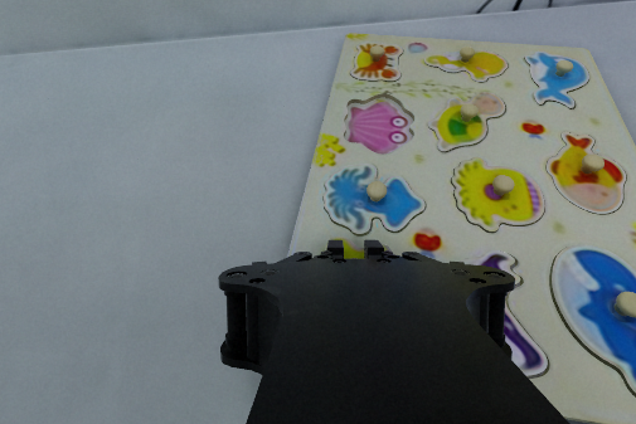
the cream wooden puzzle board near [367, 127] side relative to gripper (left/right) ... right
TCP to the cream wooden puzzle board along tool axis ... 94 millimetres
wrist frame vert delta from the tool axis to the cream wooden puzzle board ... 75 millimetres up
